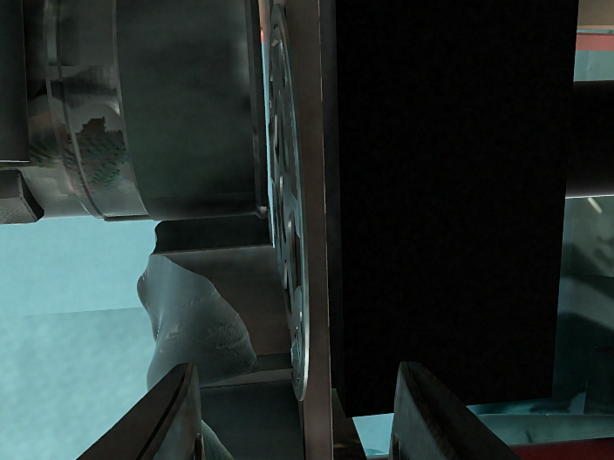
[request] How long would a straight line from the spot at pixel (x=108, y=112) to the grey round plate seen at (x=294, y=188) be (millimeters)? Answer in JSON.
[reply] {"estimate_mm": 124}
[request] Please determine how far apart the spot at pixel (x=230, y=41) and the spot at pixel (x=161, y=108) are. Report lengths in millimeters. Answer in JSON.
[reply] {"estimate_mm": 34}
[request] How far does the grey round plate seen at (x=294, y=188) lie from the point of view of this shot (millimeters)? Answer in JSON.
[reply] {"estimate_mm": 108}
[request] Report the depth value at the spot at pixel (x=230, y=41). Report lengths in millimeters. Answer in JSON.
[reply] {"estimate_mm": 204}
